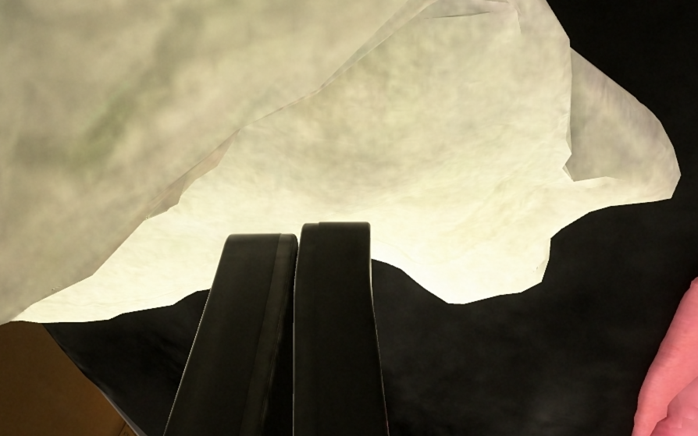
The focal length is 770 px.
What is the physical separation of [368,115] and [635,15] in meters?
0.054

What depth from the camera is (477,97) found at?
8.6 centimetres

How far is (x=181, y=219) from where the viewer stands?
0.106m

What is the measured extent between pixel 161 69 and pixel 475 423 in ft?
0.565

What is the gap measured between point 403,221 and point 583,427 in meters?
0.102

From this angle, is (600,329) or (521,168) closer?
(521,168)

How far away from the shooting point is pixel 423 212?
0.106 m

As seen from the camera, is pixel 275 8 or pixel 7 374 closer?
pixel 275 8

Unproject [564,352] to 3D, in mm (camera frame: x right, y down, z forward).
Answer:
(47, 29, 167)

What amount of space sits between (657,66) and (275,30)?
0.105 m

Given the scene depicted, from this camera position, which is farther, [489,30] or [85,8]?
[489,30]

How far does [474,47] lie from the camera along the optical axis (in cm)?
8.2

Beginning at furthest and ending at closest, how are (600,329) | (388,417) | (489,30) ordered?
(388,417)
(600,329)
(489,30)

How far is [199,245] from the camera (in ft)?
0.366

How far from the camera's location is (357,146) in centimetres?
8.8

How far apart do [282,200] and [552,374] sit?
0.325 feet

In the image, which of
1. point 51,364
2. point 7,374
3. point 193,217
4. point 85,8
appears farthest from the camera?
point 51,364

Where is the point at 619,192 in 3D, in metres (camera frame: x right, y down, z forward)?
(0.037, -0.004, 0.104)

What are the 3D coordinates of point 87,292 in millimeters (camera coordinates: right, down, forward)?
(-42, 12, 126)

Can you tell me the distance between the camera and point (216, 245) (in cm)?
11.1

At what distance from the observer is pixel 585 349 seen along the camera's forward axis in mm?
165

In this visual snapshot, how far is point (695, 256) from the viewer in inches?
5.66

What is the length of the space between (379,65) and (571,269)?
8.6 cm
